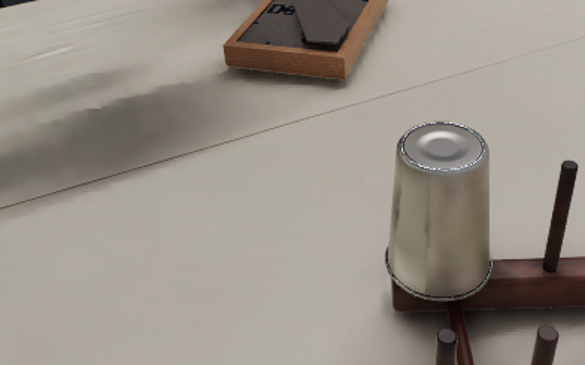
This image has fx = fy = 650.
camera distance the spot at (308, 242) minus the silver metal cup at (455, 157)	0.117 meters
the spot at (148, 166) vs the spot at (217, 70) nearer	the spot at (148, 166)
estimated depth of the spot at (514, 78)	0.568 meters
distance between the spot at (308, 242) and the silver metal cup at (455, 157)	0.147 meters
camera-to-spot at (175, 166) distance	0.516 meters
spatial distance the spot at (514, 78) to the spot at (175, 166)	0.305 meters
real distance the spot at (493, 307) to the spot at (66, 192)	0.320 meters
